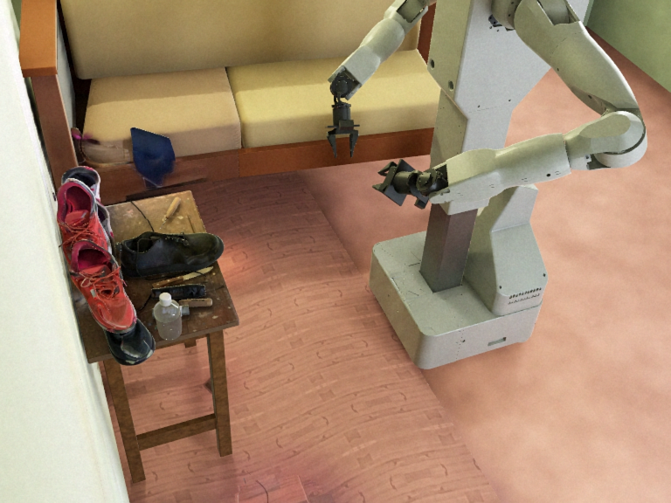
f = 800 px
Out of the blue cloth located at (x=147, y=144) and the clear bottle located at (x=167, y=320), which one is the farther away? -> the blue cloth
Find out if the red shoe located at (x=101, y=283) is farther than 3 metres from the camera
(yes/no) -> no
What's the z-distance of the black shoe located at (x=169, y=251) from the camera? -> about 2.27 metres
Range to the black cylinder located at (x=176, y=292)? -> about 2.22 metres
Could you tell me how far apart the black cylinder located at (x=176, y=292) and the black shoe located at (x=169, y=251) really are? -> about 0.13 metres
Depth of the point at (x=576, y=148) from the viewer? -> about 1.80 metres
